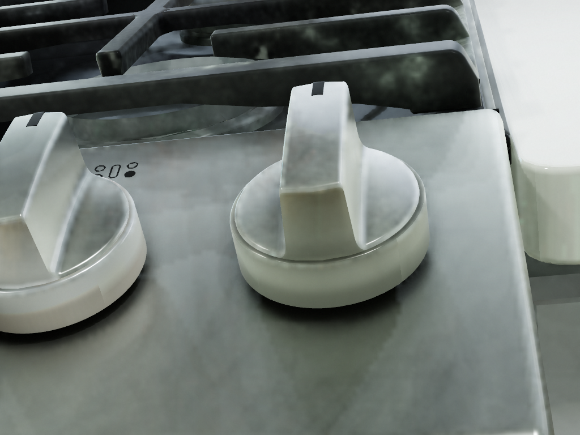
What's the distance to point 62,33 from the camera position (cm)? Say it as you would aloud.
forty-nine centimetres

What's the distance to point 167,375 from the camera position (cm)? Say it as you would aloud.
twenty-seven centimetres

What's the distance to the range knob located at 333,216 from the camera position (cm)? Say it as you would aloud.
twenty-six centimetres

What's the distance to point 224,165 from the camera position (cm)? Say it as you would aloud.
thirty-four centimetres

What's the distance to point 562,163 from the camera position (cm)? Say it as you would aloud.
thirty-two centimetres

